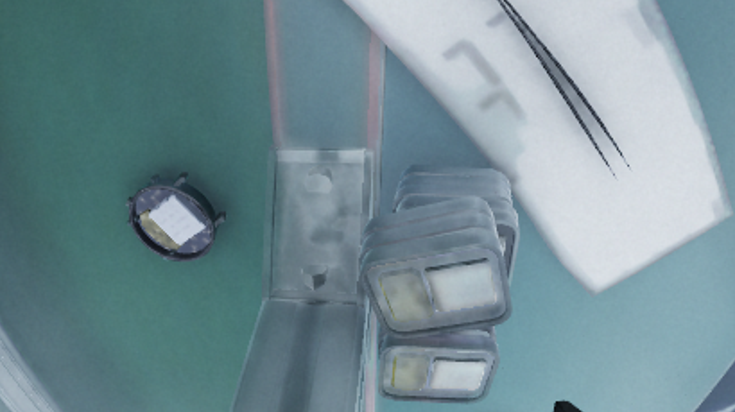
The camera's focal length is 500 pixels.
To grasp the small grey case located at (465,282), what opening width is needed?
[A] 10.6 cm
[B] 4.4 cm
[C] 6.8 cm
[B]
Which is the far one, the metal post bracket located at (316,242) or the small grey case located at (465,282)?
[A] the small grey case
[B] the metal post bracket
[B]
